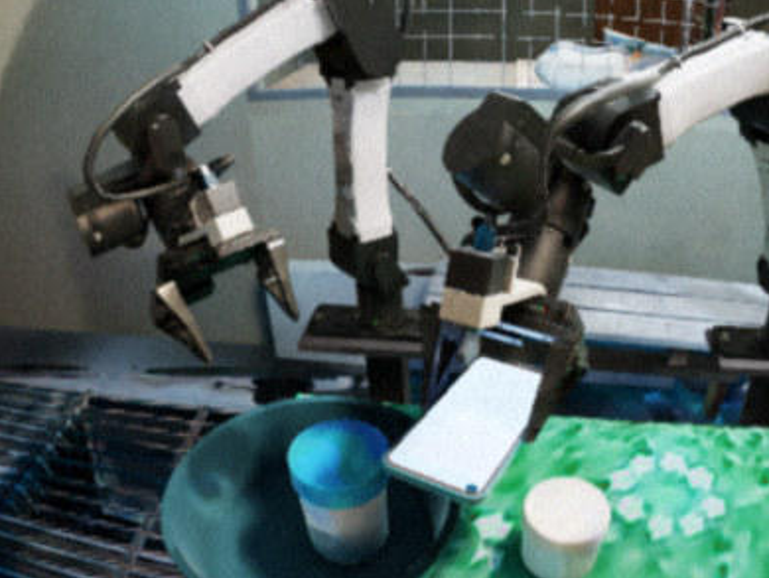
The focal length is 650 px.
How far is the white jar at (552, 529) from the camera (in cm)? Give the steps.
Physical span: about 7.1 cm
Edges: (522, 529), (607, 529)
Span in the image = 607 - 522 = 85 px
Depth = focal length * physical span / span in the image = 650 * 7.1 / 85 = 54.3 cm
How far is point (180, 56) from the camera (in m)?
1.456
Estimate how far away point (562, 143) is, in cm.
44.5
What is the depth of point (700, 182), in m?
1.458
